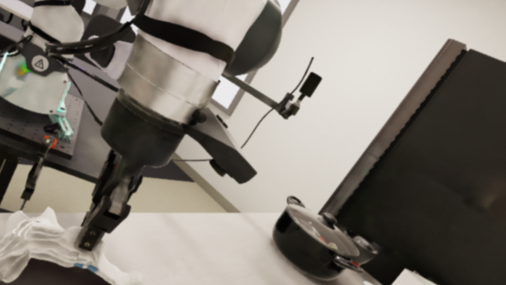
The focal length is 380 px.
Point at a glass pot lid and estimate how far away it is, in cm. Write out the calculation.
Position in the image: (314, 226)
Edges: (292, 203), (359, 253)
Apparent span = sqrt((359 - 292)^2 + (253 - 203)^2) = 84 px
Actual span: about 24.6 cm
Distance from the camera = focal length * actual span / apparent span = 380 * 24.6 / 84 = 111.3 cm
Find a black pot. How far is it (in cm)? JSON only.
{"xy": [289, 231], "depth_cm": 107.8}
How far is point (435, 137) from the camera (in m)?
1.352
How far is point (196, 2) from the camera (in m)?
0.295
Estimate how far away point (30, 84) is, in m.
0.843
